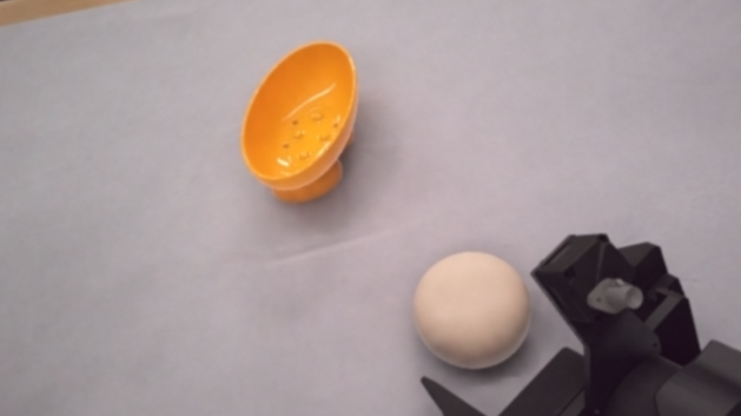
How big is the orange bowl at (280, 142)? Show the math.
Real size ~ 12.4 cm
Edge pixels: (277, 197), (326, 41)
Size in the image = sqrt((326 - 277)**2 + (197 - 41)**2) = 164 px
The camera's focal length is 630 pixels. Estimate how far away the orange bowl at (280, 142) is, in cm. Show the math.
Depth = focal length * real size / size in the image = 630 * 12.4 / 164 = 47.6 cm
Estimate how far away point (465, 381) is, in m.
0.37
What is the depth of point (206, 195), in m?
0.48
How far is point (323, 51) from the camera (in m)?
0.48
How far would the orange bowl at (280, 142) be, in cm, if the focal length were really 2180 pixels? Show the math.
Depth = focal length * real size / size in the image = 2180 * 12.4 / 164 = 164.8 cm
